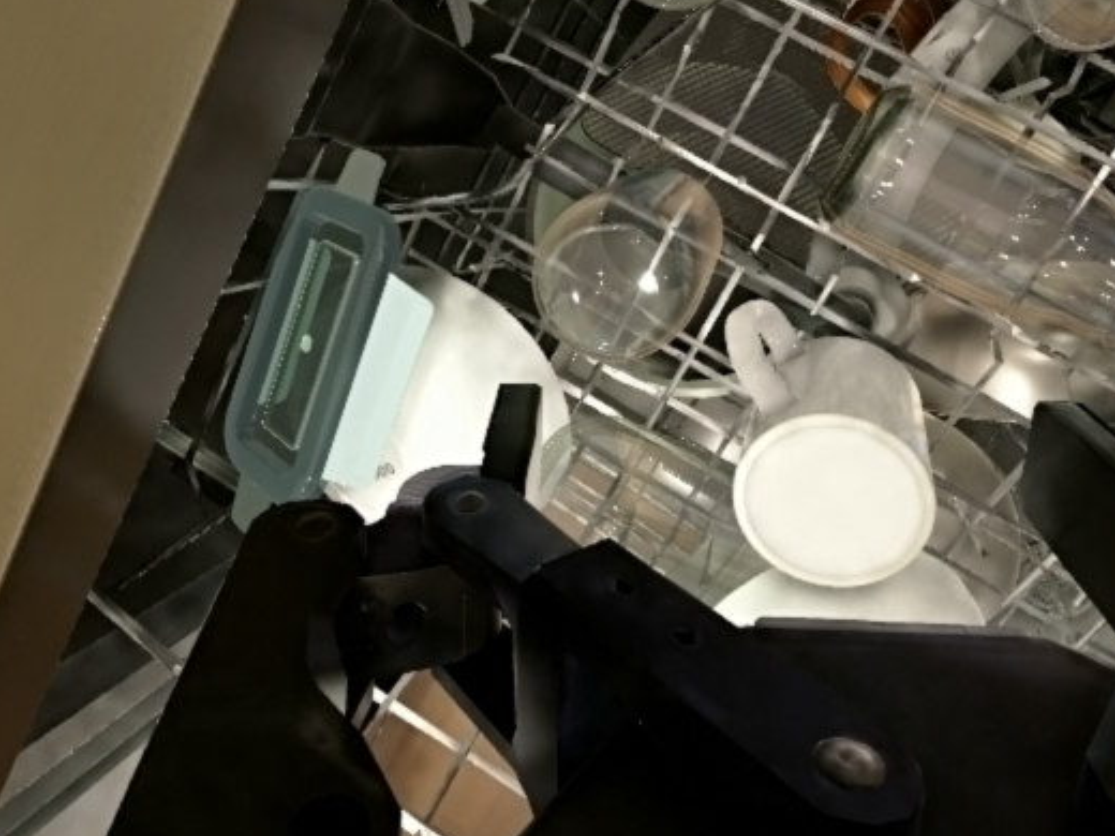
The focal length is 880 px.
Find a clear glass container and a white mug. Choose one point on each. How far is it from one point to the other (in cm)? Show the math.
Clear glass container: pixel (635, 277), depth ≈ 34.3 cm
White mug: pixel (822, 434), depth ≈ 36.2 cm
Difference in the image plane ≈ 10.1 cm
Depth difference = 36.2 - 34.3 = 1.9 cm
Distance = sqrt(difference in the image plane^2 + depth difference^2) = sqrt(10.1^2 + 1.9^2) = 10.3 cm
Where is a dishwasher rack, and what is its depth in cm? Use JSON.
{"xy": [395, 86], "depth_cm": 44.5}
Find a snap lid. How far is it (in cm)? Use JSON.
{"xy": [286, 425], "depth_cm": 41.5}
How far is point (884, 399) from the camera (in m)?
0.379
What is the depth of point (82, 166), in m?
0.190
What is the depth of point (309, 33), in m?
0.203
